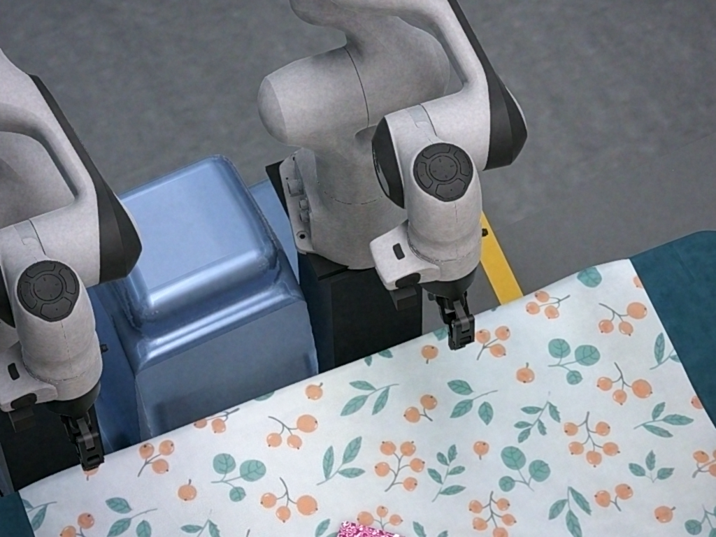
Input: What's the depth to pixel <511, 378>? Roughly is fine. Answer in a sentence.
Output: Pixel <511, 378> lies at roughly 3.4 m from the camera.
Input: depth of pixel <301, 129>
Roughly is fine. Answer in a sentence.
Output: The estimated depth of pixel <301, 129> from the camera is 3.2 m.
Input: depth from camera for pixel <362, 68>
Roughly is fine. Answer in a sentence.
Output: The distance from the camera to pixel <362, 68> comes out to 3.2 m.
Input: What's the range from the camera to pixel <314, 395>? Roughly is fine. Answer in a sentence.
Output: The distance between the lens and pixel <314, 395> is 3.4 m.
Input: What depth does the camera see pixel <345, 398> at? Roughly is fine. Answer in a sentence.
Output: Pixel <345, 398> appears at a camera distance of 3.4 m.
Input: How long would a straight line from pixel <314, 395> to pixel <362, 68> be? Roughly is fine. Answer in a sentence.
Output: Pixel <314, 395> and pixel <362, 68> are 0.5 m apart.
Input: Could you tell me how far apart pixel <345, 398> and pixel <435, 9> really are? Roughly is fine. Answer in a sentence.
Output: As the crow flies, pixel <345, 398> to pixel <435, 9> is 0.7 m.
